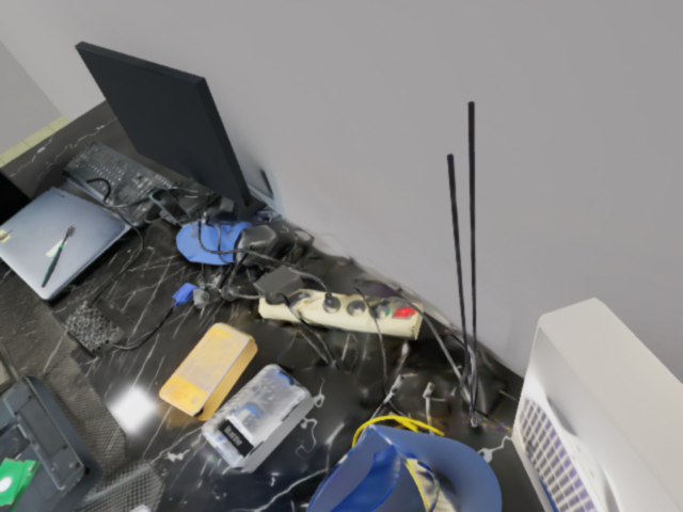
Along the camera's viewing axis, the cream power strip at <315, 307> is 82.2 centimeters out.
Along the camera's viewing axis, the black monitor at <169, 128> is 95.7 centimeters out.
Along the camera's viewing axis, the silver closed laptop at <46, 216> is 119.4 centimeters out.
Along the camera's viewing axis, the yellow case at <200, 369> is 79.5 centimeters out.
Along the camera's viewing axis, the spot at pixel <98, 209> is 116.6 centimeters out.
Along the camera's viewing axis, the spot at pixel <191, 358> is 81.3 centimeters out.
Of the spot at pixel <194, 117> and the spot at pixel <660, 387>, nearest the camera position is the spot at pixel <660, 387>.
